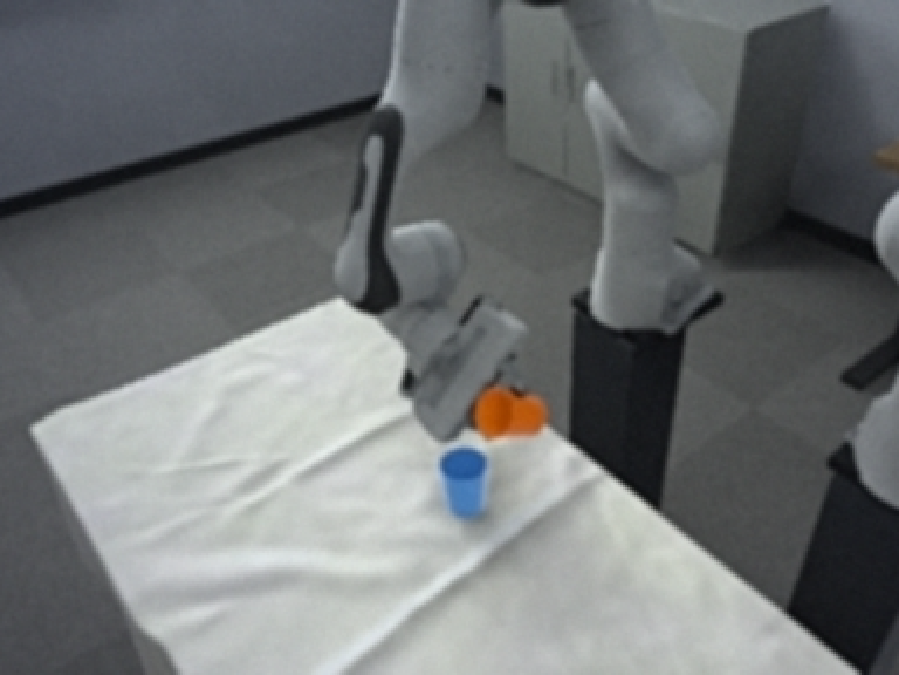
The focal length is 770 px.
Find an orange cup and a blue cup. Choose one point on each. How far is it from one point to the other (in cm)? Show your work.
Orange cup: pixel (497, 420), depth: about 103.1 cm
Blue cup: pixel (460, 462), depth: about 103.9 cm
Difference in the image plane: about 7.7 cm
Depth difference = 103.9 - 103.1 = 0.8 cm
Distance = sqrt(difference in the image plane^2 + depth difference^2) = sqrt(7.7^2 + 0.8^2) = 7.7 cm
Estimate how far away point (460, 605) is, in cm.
93.3
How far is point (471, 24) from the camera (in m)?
0.86
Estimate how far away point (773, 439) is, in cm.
216.0
